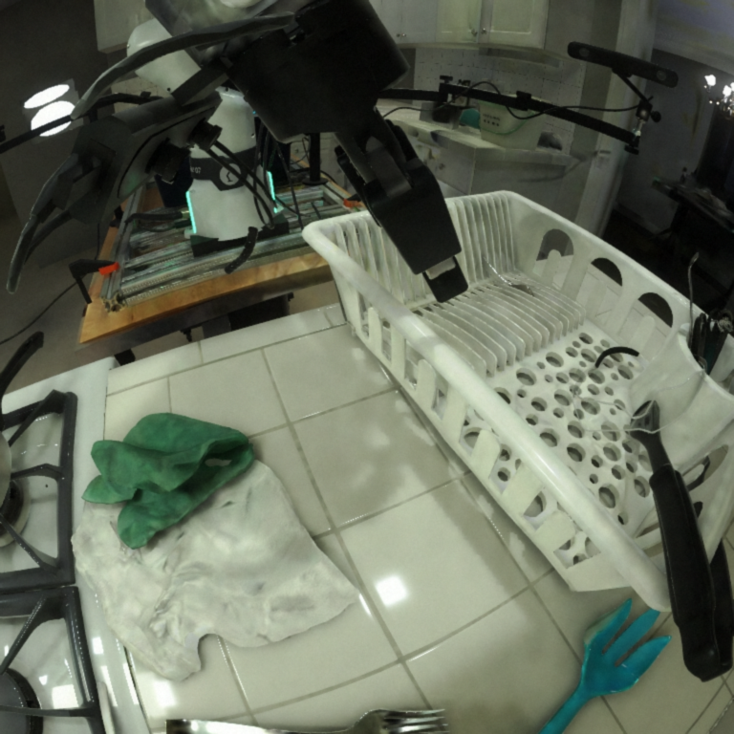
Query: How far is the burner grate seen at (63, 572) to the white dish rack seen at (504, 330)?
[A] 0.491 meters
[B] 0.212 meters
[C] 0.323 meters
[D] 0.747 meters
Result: [A]
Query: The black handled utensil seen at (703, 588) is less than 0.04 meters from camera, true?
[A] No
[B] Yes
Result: [A]
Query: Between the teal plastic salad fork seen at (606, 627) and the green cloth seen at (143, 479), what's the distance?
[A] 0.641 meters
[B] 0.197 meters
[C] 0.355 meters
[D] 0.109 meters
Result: [C]
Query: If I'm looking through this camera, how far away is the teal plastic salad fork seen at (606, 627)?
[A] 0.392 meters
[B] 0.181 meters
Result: [B]
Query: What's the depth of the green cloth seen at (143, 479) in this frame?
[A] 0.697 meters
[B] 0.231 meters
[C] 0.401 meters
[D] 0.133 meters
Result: [B]
